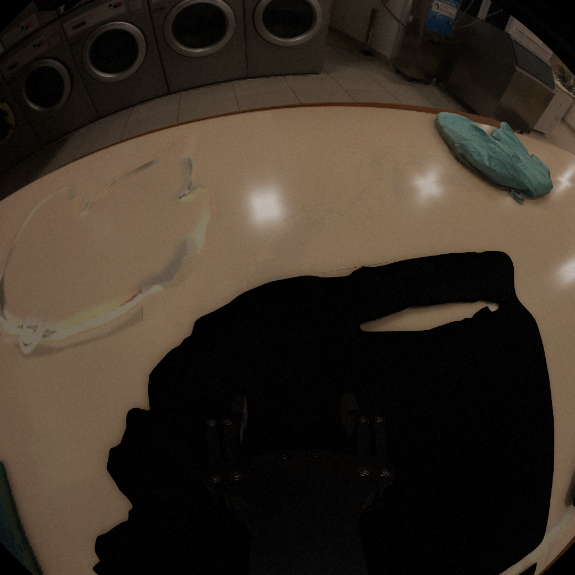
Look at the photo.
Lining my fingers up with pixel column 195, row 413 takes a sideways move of nine centimetres to the left.
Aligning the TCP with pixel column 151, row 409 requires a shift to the left.
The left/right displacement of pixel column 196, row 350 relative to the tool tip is nine centimetres to the left.
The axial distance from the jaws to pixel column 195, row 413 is three centimetres.
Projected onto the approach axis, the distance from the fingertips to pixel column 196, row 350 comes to seven centimetres.
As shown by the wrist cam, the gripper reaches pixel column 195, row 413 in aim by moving down.
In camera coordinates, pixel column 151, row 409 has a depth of twenty-one centimetres.
